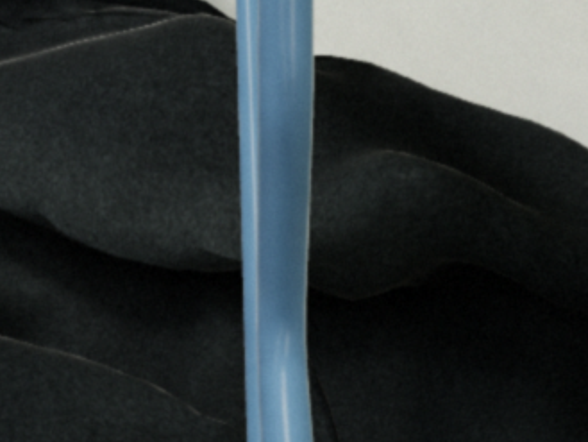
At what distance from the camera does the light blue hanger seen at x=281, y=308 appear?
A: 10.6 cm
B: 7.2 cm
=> B: 7.2 cm
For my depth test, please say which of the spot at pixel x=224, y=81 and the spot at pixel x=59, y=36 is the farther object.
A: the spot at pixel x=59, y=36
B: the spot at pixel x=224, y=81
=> A: the spot at pixel x=59, y=36
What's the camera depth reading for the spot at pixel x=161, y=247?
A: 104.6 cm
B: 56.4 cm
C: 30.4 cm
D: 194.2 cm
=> C: 30.4 cm
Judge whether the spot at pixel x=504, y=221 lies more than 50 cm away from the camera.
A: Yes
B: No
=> B: No
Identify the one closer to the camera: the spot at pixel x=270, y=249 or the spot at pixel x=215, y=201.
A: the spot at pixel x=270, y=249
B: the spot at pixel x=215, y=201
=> A: the spot at pixel x=270, y=249
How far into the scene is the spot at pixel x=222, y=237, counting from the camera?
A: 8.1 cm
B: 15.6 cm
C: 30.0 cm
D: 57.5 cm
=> C: 30.0 cm
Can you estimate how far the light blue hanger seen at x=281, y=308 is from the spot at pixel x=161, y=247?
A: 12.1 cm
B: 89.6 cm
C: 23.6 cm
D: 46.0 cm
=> C: 23.6 cm
